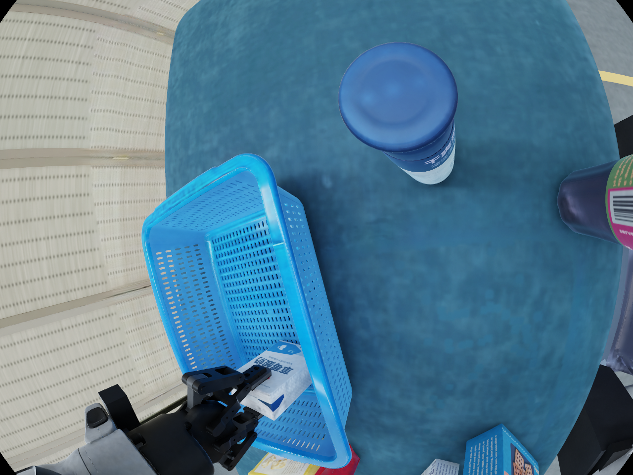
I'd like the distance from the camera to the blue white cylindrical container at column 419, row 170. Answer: 14.6 centimetres.
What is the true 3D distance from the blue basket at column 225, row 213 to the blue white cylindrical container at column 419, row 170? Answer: 26.3 centimetres.
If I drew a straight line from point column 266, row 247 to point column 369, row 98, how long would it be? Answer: 27.9 centimetres.
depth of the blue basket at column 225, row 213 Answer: 33.5 centimetres.
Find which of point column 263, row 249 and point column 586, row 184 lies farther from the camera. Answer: Point column 263, row 249.
